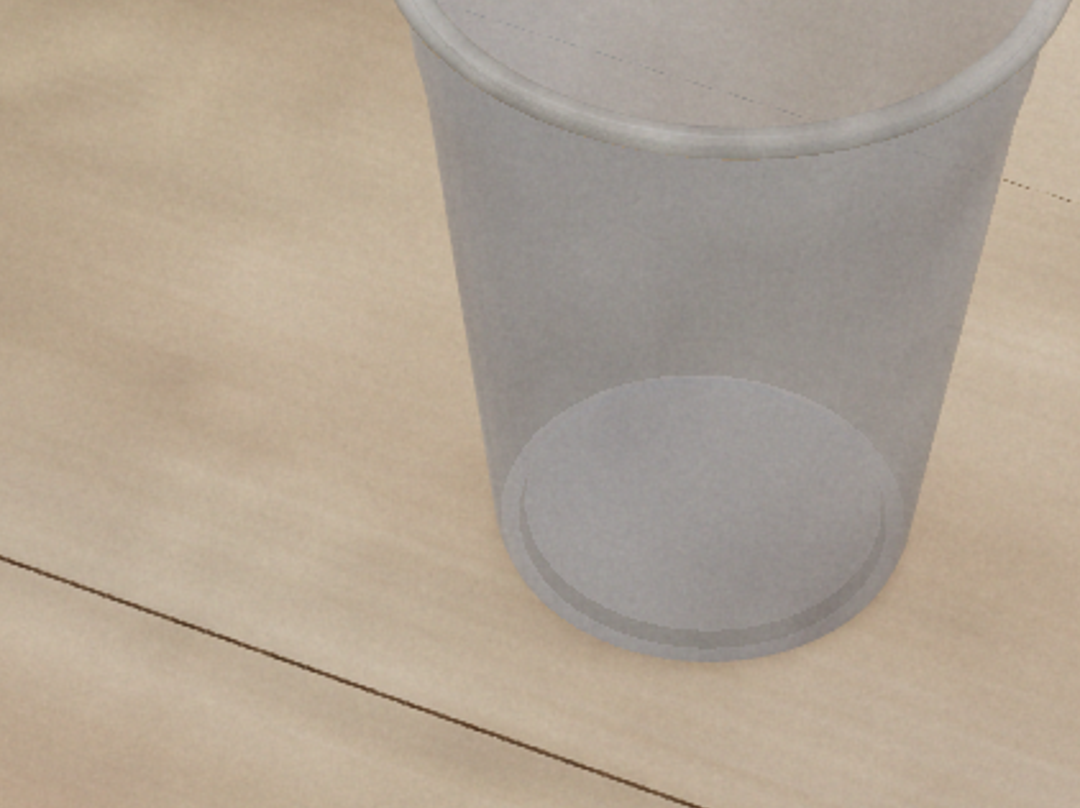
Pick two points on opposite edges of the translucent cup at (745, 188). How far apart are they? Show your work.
Real size ≈ 8.9 cm
Edge pixels: (424, 91), (979, 260)
Apparent size = √((979 − 424)² + (260 − 91)²) = 580 px
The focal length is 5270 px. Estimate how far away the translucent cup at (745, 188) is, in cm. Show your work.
Depth = focal length × real size ÷ apparent size = 5270 × 8.9 ÷ 580 = 80.9 cm
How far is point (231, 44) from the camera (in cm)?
95.1
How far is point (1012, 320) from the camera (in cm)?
90.1
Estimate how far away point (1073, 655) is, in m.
0.841
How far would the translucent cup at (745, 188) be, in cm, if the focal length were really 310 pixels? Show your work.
Depth = focal length × real size ÷ apparent size = 310 × 8.9 ÷ 580 = 4.8 cm
